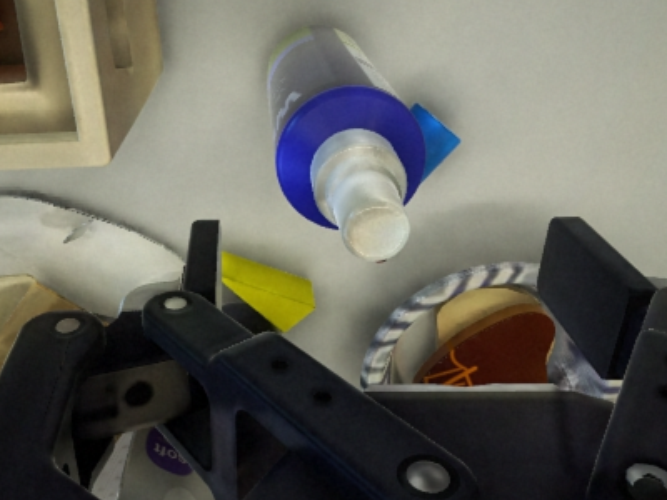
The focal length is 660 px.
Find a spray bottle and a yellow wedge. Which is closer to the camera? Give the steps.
Spray bottle: at (352, 90), depth ≈ 20.8 cm
Yellow wedge: at (270, 300), depth ≈ 36.6 cm
Compare the depths: 20.8 < 36.6
Answer: spray bottle
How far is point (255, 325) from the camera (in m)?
0.364
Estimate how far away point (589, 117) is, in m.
0.351
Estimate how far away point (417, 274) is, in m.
0.393
